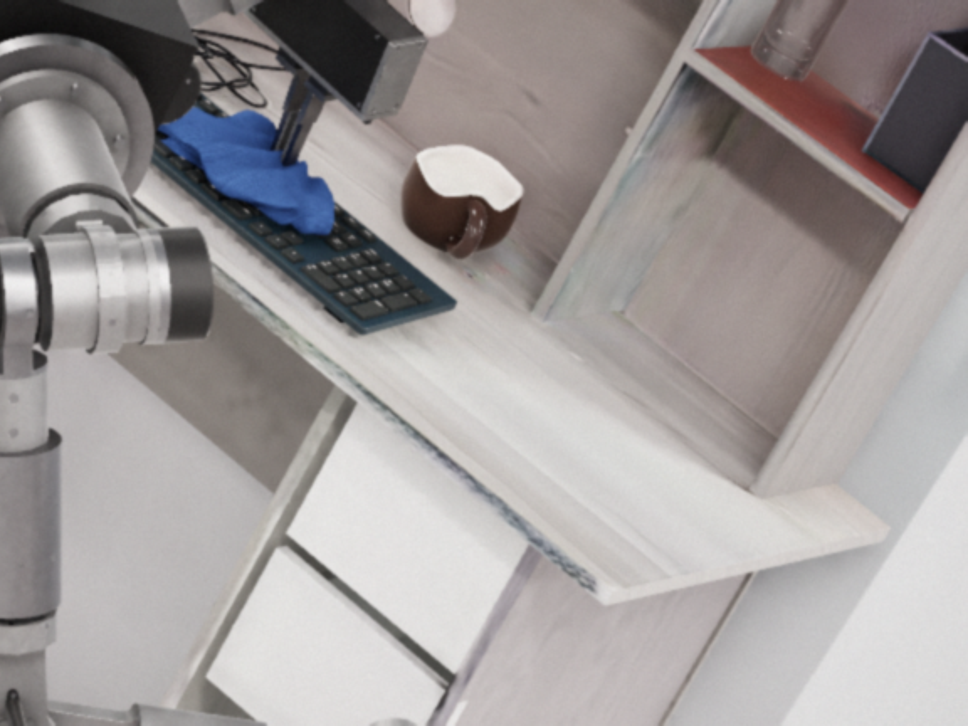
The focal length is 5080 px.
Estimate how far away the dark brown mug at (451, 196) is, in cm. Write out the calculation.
Real span ≈ 10.2 cm
Endpoints: (407, 173), (510, 228)
Span in the image = √((510 − 407)² + (228 − 173)²) = 117 px
Distance = focal length × real span / span in the image = 5080 × 10.2 / 117 = 442.9 cm
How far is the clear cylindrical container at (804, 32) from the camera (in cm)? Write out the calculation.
Real span ≈ 5.3 cm
Endpoints: (770, 13), (825, 44)
Span in the image = √((825 − 770)² + (44 − 13)²) = 63 px
Distance = focal length × real span / span in the image = 5080 × 5.3 / 63 = 427.4 cm
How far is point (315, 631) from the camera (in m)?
4.173
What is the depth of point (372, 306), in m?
4.164
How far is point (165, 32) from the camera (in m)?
3.428
